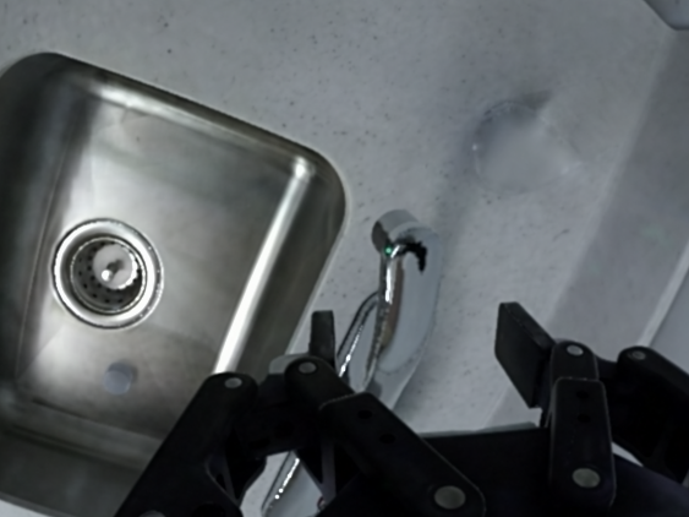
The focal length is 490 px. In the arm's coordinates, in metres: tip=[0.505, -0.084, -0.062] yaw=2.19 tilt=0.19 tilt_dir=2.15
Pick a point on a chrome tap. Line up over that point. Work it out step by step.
Chrome tap: pixel (394, 328)
Where the gripper would land: (394, 300)
Gap right in the picture ≈ 0.001 m
Gap up in the picture ≈ -0.014 m
Picture right, in the arm's axes = (cos(yaw), sin(yaw)) = (cos(2.19), sin(2.19)) = (-0.580, 0.814)
Picture up, in the arm's axes = (-sin(yaw), cos(yaw)) = (-0.814, -0.580)
Move = gap right * picture right + gap up * picture up = 0.001 * (-0.580, 0.814) + (-0.014) * (-0.814, -0.580) = (0.011, 0.009) m
Goal = tip + move = (0.505, -0.084) + (0.011, 0.009) = (0.516, -0.075) m
Distance to move = sqrt(0.011^2 + 0.009^2) = 0.014 m
Lined up before moving (within 0.02 m)? 0.014 < 0.02, so yes
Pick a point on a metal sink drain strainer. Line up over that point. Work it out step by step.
Metal sink drain strainer: pixel (105, 265)
Where the gripper would land: (394, 300)
Gap right in the picture ≈ -0.200 m
Gap up in the picture ≈ -0.074 m (as if seen from straight overhead; perspective puts the point's pixel above the landing spot)
Picture right, in the arm's axes = (cos(yaw), sin(yaw)) = (cos(2.19), sin(2.19)) = (-0.580, 0.814)
Picture up, in the arm's axes = (-sin(yaw), cos(yaw)) = (-0.814, -0.580)
Move = gap right * picture right + gap up * picture up = -0.200 * (-0.580, 0.814) + (-0.074) * (-0.814, -0.580) = (0.176, -0.120) m
Goal = tip + move = (0.505, -0.084) + (0.176, -0.120) = (0.681, -0.204) m
Distance to move = sqrt(0.176^2 + (-0.120)^2) = 0.213 m
Lined up before moving (within 0.02 m)? 0.213 >= 0.02, so no
